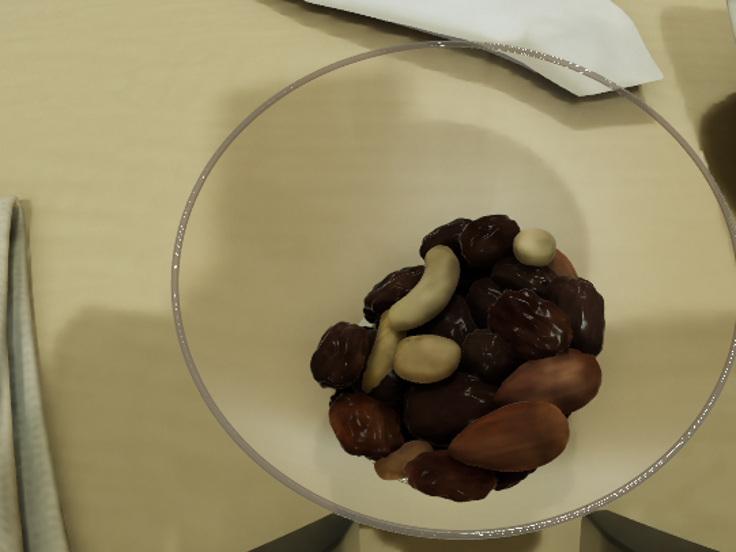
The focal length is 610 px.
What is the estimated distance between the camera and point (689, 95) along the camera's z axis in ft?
0.623

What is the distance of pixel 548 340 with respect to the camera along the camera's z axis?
0.117 metres

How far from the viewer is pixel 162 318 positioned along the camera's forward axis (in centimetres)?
16.5

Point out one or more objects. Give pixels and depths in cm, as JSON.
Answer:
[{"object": "dried fruit", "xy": [527, 324], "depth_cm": 11.8}, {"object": "raisin", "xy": [584, 324], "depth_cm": 11.7}]

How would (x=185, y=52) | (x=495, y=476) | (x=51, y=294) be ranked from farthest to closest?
(x=185, y=52) > (x=51, y=294) > (x=495, y=476)

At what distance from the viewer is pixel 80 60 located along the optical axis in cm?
22.9

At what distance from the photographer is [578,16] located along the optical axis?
196 millimetres

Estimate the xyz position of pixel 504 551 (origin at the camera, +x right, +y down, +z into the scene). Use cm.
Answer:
(2.9, 6.3, 12.7)

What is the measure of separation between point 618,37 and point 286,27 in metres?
0.127

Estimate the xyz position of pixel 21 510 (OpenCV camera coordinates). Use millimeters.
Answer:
(-90, 62, 133)

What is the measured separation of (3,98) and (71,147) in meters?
0.059

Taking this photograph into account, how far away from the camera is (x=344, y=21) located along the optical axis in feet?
0.735

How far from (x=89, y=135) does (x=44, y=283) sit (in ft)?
0.202

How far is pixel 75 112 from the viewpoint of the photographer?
0.697 ft

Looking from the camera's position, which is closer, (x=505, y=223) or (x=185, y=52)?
(x=505, y=223)

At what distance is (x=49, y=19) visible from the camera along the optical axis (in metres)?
0.250

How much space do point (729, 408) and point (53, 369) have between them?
0.602 ft

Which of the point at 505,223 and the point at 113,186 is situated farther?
the point at 113,186
